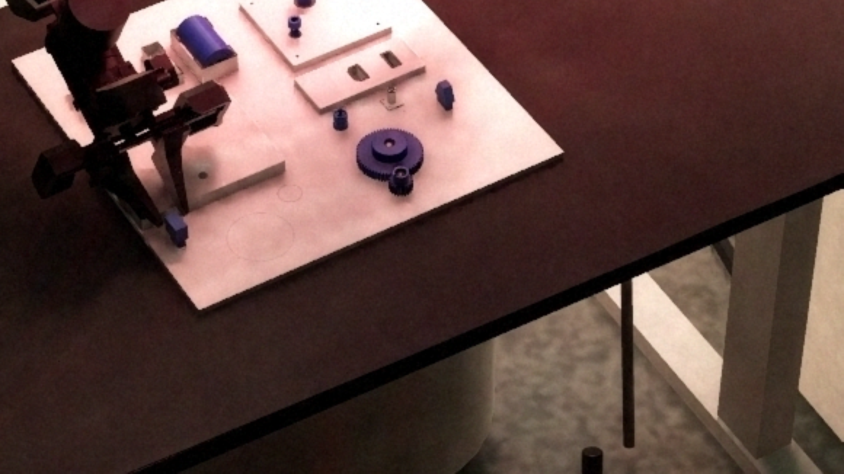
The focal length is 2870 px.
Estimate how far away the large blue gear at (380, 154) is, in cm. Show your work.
Physical span ≈ 6.1 cm
Endpoints: (356, 154), (423, 154)
Span in the image = 423 − 356 = 67 px
Depth = focal length × physical span / span in the image = 2870 × 6.1 / 67 = 261.3 cm
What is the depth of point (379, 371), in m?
2.47
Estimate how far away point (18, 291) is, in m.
2.55
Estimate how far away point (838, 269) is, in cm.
328.8
